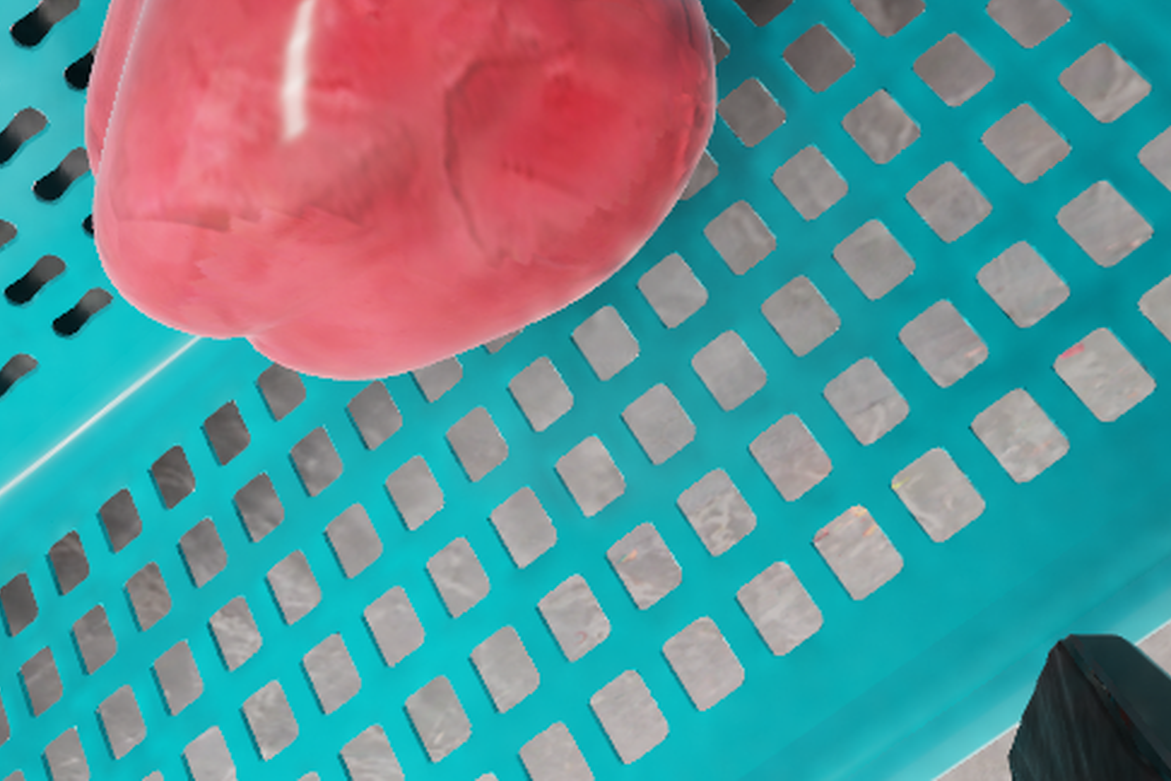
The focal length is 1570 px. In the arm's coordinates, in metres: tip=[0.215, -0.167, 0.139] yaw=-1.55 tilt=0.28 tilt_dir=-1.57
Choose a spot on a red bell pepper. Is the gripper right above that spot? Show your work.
Red bell pepper: at (480, 160)
Spot straight below the gripper: (245, 177)
Error right in the picture ≈ 0.023 m
Error up in the picture ≈ 0.000 m
Picture right, in the arm's axes = (cos(yaw), sin(yaw)) = (cos(-1.55), sin(-1.55)) = (0.021, -1.000)
Picture up, in the arm's axes = (-sin(yaw), cos(yaw)) = (1.000, 0.021)
Move = error right × picture right + error up × picture up = 0.023 × (0.021, -1.000) + 0.000 × (1.000, 0.021) = (0.000, -0.023) m
Target = tip + move = (0.215, -0.167) + (0.000, -0.023) = (0.215, -0.190) m
Distance to move = √(0.000² + (-0.023)²) = 0.023 m
Lined up (within 0.02 m)? 0.023 ≥ 0.02, so no
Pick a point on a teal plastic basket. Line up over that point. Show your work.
Teal plastic basket: at (974, 671)
Spot straight below the gripper: (245, 177)
Error right in the picture ≈ 0.062 m
Error up in the picture ≈ -0.041 m
Picture right, in the arm's axes = (cos(yaw), sin(yaw)) = (cos(-1.55), sin(-1.55)) = (0.021, -1.000)
Picture up, in the arm's axes = (-sin(yaw), cos(yaw)) = (1.000, 0.021)
Move = error right × picture right + error up × picture up = 0.062 × (0.021, -1.000) + (-0.041) × (1.000, 0.021) = (-0.040, -0.063) m
Target = tip + move = (0.215, -0.167) + (-0.040, -0.063) = (0.175, -0.230) m
Distance to move = √((-0.040)² + (-0.063)²) = 0.075 m
Lined up before the move (within 0.02 m)? 0.075 ≥ 0.02, so no
